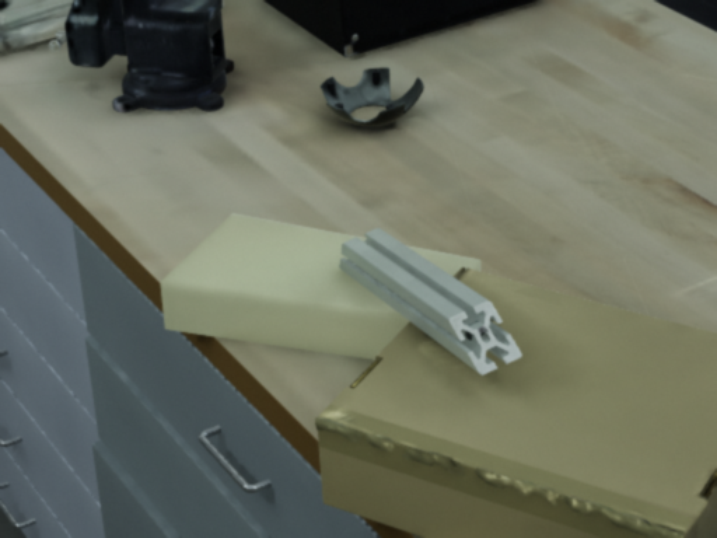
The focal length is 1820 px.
Input: Length of the straight line joining the silver metal bar near column 425, row 296 and the small dark grey bracket near column 338, row 98?
[A] 0.43 metres
[B] 0.62 metres
Output: [B] 0.62 metres
Input: How far into the scene is the silver metal bar near column 425, row 296, counting from the camera?
[A] 8.67 metres
[B] 4.80 metres
[C] 1.47 metres
[D] 2.66 metres
Output: [C] 1.47 metres
Input: Which is closest to the camera between point column 66, row 519 and the small dark grey bracket near column 338, row 98?
[A] the small dark grey bracket near column 338, row 98
[B] point column 66, row 519
Output: [A] the small dark grey bracket near column 338, row 98
Input: Distance of the dark grey vise near column 178, row 31 from the lens?
[A] 2.05 metres
[B] 3.59 metres
Output: [A] 2.05 metres
Input: From where this photo was taken, how far away is point column 213, row 28?
[A] 2.06 metres
[B] 0.46 metres
[C] 0.97 metres
Output: [A] 2.06 metres
